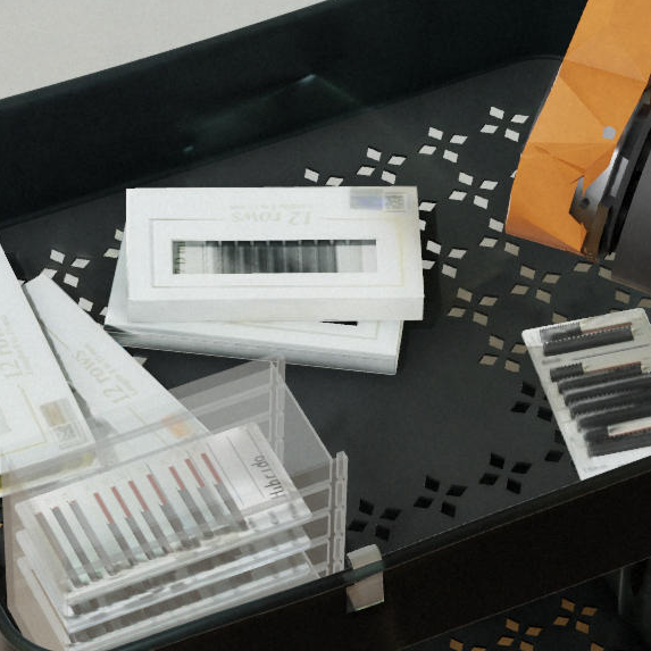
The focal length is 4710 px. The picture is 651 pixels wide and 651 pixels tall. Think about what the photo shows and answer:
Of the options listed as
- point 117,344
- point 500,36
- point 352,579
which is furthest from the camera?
point 500,36

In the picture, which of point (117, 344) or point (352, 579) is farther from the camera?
point (117, 344)

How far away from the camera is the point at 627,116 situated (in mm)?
1382

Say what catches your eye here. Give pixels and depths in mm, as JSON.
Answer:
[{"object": "white box", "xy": [181, 275], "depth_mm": 1860}]

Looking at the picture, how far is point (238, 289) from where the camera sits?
6.088 ft

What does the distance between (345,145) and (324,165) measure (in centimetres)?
1.4

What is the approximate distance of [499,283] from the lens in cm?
189.9

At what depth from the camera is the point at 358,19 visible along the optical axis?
6.309 ft

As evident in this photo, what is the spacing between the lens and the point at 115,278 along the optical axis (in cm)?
187.7

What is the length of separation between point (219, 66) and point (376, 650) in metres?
0.274

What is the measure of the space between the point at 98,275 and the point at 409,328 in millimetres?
128

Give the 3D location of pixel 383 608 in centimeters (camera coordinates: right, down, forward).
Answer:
(2.1, 10.4, 174.2)

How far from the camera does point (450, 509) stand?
7.166ft

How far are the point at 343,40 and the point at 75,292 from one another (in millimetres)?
154

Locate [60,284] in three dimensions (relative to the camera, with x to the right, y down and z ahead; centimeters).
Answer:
(-10.6, -1.6, 189.3)

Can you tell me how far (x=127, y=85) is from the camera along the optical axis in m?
1.888

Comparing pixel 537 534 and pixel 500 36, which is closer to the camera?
pixel 537 534

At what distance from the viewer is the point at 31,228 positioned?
191.4 centimetres
